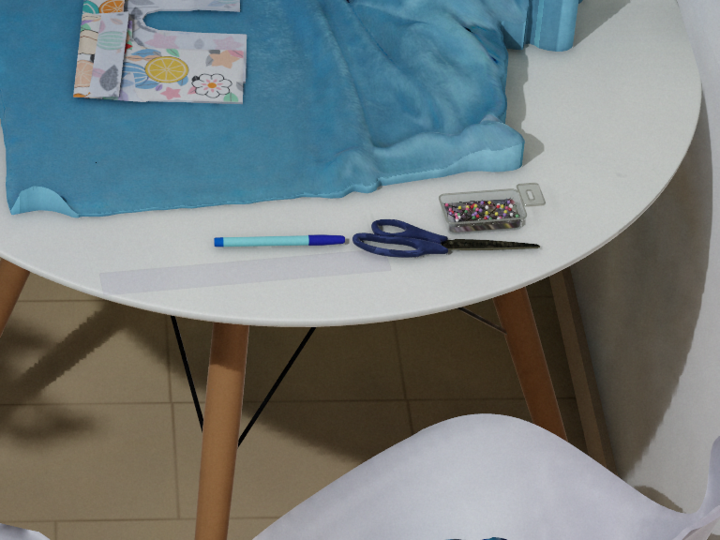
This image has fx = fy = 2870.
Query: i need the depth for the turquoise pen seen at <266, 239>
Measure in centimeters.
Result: 309
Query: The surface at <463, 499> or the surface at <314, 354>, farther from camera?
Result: surface at <314, 354>
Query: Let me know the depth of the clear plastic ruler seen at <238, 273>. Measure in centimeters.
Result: 305
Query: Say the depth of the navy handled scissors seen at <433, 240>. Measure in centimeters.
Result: 310
